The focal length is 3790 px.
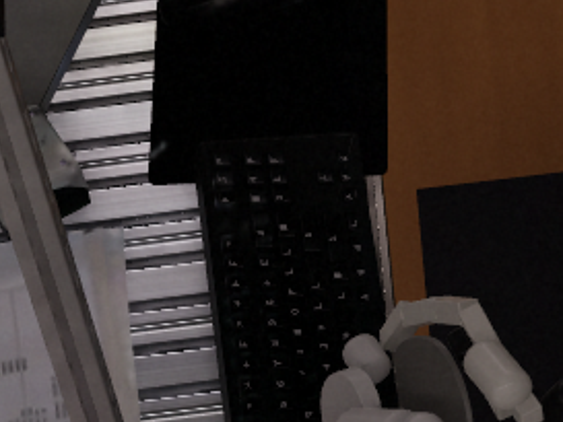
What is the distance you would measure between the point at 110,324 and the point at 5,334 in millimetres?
81

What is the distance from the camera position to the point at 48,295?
2460mm

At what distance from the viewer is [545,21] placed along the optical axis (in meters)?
3.950

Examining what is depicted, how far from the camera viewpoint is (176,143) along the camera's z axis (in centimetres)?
300.4

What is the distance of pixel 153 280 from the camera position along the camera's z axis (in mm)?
2937

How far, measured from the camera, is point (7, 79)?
2254 mm

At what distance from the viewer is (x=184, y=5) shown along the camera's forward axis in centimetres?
304.8

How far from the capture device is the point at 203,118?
118.67 inches

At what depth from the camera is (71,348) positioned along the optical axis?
8.253 ft

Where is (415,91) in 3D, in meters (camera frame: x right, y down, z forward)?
(0.139, -0.124, 3.921)

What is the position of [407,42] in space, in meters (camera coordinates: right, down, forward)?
(0.131, -0.177, 3.958)

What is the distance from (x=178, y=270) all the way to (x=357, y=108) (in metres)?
0.199

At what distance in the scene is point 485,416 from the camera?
368.7 centimetres

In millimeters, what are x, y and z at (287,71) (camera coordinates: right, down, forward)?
(5, -112, 3030)
